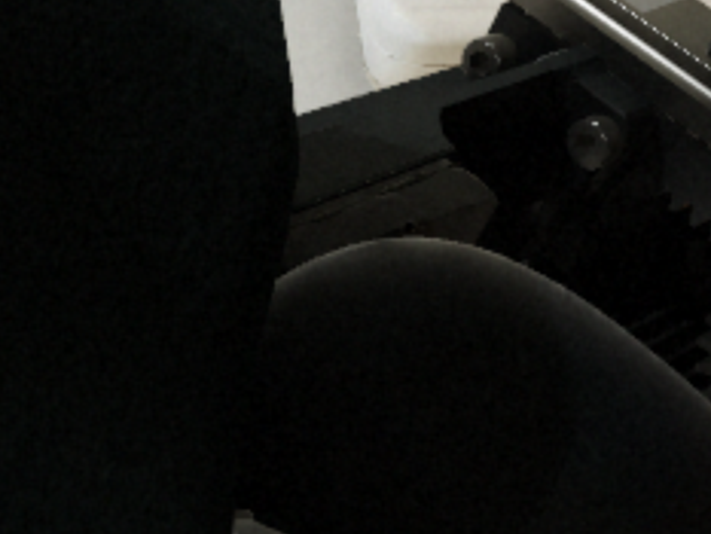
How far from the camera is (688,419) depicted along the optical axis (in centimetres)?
12.9

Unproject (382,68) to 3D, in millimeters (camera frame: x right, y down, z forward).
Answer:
(5, -36, 367)

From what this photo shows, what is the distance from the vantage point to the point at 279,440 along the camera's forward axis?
0.12 m

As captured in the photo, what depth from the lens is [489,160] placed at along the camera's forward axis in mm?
173

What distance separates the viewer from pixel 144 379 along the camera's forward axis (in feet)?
0.30

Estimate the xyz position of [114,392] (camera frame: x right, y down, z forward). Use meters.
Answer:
(-0.011, 0.006, 0.089)

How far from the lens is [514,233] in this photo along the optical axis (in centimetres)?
17.8

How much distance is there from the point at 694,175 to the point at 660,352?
0.02 m

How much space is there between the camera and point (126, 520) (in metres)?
0.09

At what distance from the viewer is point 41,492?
0.08 metres

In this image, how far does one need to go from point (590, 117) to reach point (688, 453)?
0.05m

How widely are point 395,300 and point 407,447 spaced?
1.2 centimetres

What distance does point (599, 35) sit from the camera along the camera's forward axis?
0.583 feet

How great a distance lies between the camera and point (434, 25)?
35.7 cm

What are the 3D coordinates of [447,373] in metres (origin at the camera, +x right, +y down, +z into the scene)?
(0.006, 0.007, 0.125)
